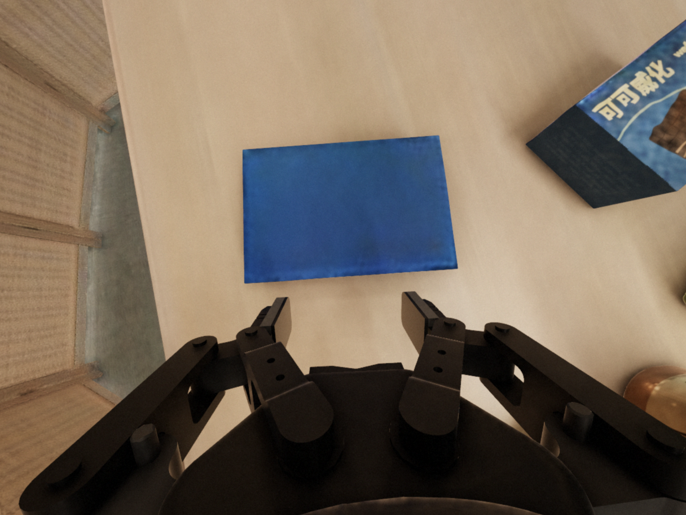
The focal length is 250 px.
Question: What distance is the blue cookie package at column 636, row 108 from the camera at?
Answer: Approximately 0.18 m

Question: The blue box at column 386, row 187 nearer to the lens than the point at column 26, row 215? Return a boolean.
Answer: True

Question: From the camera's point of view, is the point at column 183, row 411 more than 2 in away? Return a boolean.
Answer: True

